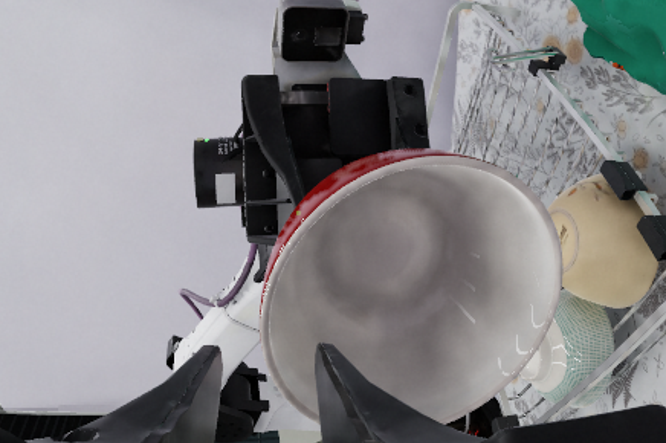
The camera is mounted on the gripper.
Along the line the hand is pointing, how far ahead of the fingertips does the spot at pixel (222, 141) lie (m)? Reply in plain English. Estimated 0.240 meters.
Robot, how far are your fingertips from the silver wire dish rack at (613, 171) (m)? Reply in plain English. 0.294 meters away.
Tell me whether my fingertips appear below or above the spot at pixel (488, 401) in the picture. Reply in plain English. The fingertips appear above the spot at pixel (488, 401) in the picture.
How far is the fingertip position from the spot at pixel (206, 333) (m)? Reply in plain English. 0.349 meters from the fingertips.
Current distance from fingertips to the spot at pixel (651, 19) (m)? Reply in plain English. I'd put it at 0.347 meters.
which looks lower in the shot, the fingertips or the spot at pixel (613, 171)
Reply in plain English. The fingertips are lower in the shot.
